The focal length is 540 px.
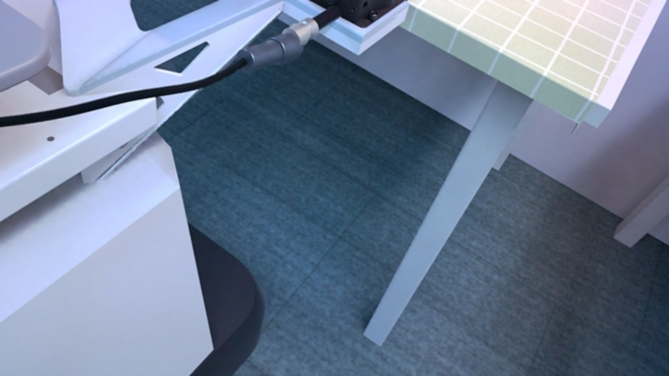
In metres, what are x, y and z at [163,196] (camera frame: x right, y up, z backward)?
(-0.190, -0.009, -0.599)

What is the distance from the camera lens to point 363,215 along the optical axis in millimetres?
1326

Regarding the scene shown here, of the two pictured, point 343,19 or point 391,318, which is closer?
point 343,19

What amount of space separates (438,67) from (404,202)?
427 mm

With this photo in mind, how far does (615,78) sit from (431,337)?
75.4cm

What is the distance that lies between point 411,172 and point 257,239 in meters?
0.471

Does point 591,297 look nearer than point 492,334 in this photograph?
No

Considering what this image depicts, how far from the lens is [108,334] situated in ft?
1.995

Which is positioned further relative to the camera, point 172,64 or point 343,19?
point 172,64

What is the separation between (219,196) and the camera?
4.208ft

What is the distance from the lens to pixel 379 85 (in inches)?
65.11

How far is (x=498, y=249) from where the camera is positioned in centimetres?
133.7

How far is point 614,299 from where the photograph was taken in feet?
4.278

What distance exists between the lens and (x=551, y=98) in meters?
0.524

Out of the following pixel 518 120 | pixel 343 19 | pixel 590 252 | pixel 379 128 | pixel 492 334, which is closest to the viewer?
pixel 343 19

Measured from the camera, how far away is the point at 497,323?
3.947 ft

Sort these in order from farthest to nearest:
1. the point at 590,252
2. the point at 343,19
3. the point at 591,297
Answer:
the point at 590,252, the point at 591,297, the point at 343,19

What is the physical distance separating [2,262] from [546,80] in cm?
53.7

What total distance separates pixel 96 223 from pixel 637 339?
121.1cm

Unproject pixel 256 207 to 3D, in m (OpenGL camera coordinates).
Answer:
(-0.186, -0.046, -1.282)

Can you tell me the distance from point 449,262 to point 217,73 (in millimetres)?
1003

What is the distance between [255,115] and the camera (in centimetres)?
147.5

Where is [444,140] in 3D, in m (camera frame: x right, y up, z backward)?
(0.317, 0.138, -1.553)
